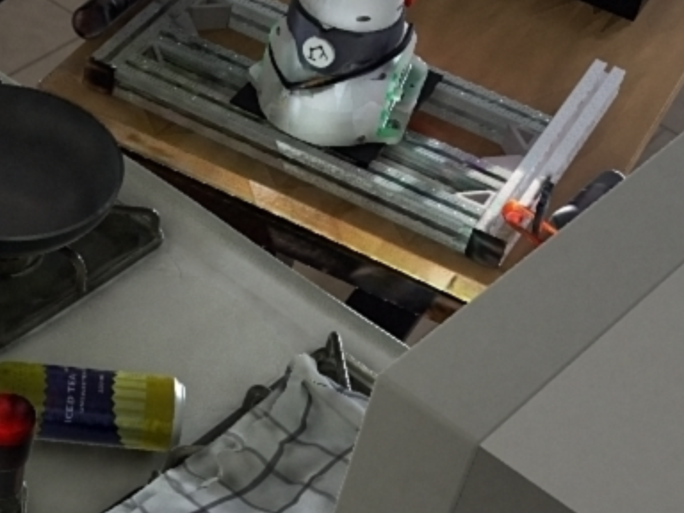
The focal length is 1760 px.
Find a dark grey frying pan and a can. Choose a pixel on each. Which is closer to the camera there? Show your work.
Dark grey frying pan: at (40, 170), depth ~ 152.6 cm
Can: at (114, 401), depth ~ 131.3 cm
Depths: 131.3 < 152.6
Answer: can
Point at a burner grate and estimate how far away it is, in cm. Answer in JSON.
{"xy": [143, 221], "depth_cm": 154.7}
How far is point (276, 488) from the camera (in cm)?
129.8
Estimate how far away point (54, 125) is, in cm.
154.8
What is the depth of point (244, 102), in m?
1.931
